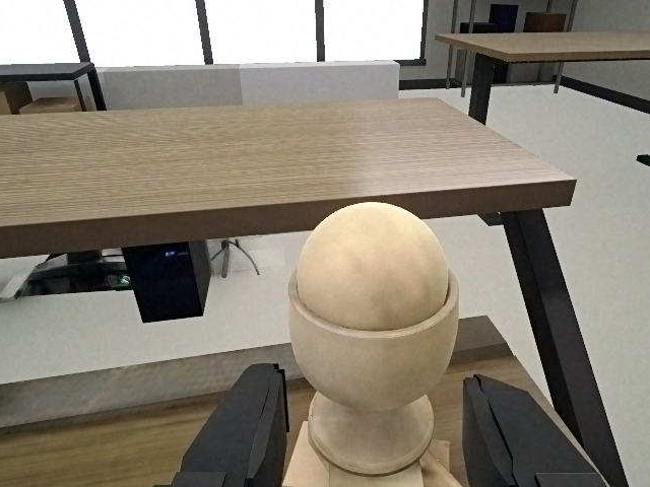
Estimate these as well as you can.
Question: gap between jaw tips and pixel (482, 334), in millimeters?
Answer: 216

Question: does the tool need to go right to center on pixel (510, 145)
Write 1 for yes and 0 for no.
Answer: 1

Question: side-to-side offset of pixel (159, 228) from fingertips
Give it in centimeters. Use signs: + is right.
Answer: -9.0

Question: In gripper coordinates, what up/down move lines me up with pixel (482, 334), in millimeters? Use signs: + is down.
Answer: 94

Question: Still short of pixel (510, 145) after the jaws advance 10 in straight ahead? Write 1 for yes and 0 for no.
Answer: 0

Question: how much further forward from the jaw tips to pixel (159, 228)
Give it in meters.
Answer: 0.082

